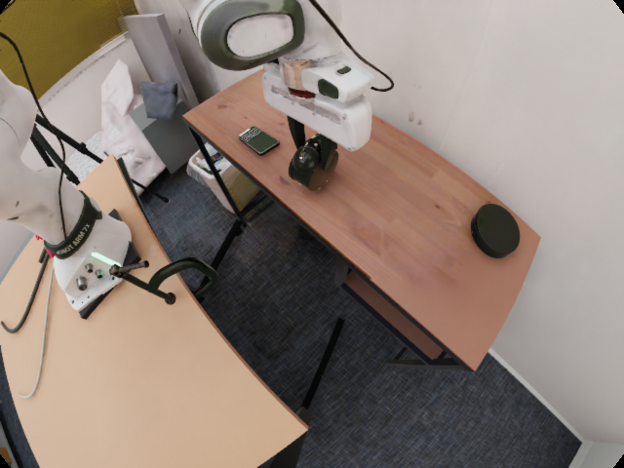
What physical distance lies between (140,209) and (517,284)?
0.841 metres

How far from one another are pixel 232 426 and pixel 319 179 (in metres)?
0.456

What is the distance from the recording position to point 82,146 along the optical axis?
2.572 feet

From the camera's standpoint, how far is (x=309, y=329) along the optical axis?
1.116 metres

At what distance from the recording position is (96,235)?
35.8 cm

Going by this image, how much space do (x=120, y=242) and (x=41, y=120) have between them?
791 millimetres

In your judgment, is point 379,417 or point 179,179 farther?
point 179,179

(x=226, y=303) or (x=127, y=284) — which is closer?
(x=127, y=284)

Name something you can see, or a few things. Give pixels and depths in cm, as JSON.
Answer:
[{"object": "handheld electronic gadget", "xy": [263, 141], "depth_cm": 60.1}]

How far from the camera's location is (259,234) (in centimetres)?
134.3

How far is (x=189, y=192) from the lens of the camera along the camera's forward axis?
59.31 inches

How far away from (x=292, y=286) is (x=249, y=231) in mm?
378

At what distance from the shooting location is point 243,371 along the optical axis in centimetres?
34.8

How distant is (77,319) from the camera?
0.386 meters

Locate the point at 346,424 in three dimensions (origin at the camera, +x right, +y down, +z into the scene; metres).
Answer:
(0.147, 0.811, 0.909)

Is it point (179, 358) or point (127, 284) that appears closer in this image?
point (179, 358)

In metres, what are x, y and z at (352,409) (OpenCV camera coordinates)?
(0.172, 0.750, 0.939)

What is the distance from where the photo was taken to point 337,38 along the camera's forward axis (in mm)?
263
